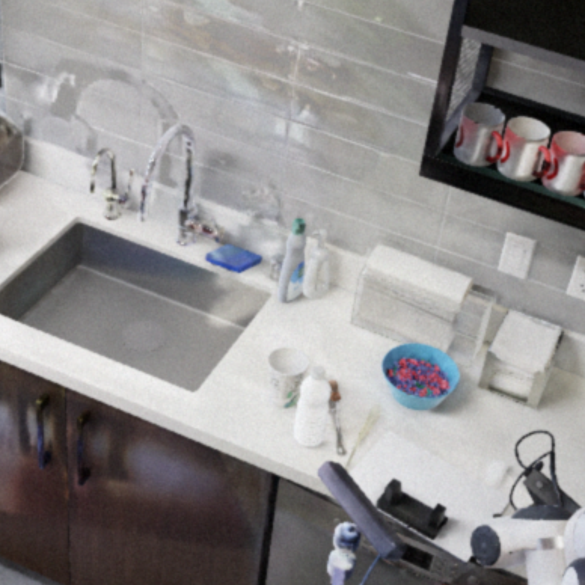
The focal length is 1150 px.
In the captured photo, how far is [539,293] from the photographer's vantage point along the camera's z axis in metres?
2.634

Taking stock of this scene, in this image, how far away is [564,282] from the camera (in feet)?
8.487

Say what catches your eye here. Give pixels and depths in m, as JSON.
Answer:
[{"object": "dish soap bottle", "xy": [291, 270], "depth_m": 2.726}, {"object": "mug", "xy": [569, 177], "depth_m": 2.068}, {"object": "folded paper towels", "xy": [441, 276], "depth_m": 2.621}]

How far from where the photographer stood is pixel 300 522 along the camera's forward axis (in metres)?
2.487

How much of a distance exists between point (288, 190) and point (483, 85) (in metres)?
0.612

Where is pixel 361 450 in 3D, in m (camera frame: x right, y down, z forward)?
(0.146, 0.333, 2.452)

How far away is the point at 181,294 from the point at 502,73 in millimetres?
1064

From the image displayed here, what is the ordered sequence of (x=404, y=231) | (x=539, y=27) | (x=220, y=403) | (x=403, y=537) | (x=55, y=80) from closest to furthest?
(x=539, y=27) < (x=403, y=537) < (x=220, y=403) < (x=404, y=231) < (x=55, y=80)

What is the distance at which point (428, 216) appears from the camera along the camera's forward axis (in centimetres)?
264.4

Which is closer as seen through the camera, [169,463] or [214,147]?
[169,463]

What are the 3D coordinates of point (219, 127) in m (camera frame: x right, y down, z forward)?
(-0.176, -0.398, 2.761)

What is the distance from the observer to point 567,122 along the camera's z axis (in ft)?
7.582

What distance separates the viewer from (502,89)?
2379mm

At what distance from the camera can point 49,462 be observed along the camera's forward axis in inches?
108.54

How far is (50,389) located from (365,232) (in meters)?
0.810

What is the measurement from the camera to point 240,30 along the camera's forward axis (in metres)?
2.578

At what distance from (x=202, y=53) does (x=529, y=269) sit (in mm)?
907

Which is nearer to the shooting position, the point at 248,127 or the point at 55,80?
the point at 248,127
